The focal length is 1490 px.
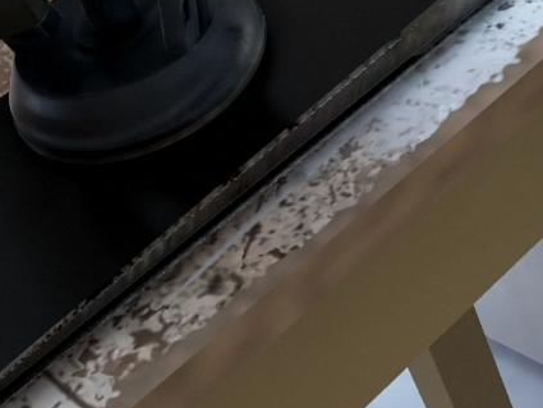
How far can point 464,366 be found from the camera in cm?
85.7

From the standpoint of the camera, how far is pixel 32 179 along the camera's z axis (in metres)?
0.306

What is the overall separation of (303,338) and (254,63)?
2.25 inches

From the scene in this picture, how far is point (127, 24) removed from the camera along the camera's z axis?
0.306 meters

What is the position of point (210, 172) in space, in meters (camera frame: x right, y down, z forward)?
(-0.012, -0.006, 0.288)

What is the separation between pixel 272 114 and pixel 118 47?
0.036 metres

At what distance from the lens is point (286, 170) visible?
11.62 inches

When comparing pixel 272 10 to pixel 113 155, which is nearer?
pixel 113 155

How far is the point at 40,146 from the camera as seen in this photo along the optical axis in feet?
1.014

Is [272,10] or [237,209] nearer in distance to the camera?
[237,209]

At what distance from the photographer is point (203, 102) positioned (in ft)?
0.972

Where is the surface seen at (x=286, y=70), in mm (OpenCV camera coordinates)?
(3, -27, 302)

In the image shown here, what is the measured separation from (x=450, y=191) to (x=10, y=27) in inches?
3.88

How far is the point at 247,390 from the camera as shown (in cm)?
30.2

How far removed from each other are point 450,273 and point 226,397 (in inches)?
2.41

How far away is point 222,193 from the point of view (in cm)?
28.8

